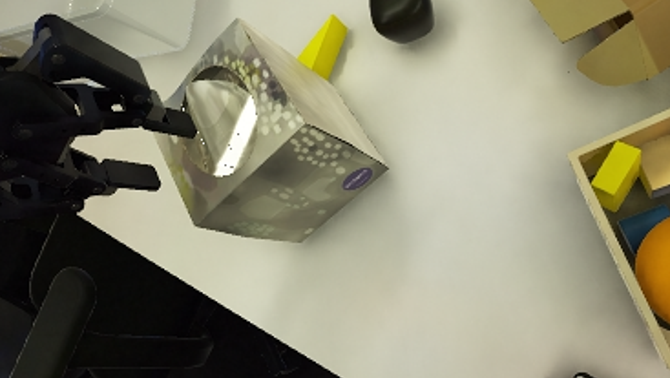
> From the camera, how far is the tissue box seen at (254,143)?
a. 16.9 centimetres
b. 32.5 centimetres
b
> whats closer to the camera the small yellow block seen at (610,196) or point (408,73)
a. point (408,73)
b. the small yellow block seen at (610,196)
b
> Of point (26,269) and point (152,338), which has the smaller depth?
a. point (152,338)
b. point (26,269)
a
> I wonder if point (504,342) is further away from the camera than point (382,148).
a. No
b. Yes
a
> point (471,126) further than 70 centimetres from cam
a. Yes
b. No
b
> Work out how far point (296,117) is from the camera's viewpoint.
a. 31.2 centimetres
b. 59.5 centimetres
a
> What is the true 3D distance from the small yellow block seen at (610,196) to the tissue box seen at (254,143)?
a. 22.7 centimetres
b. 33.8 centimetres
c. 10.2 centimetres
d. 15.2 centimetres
a
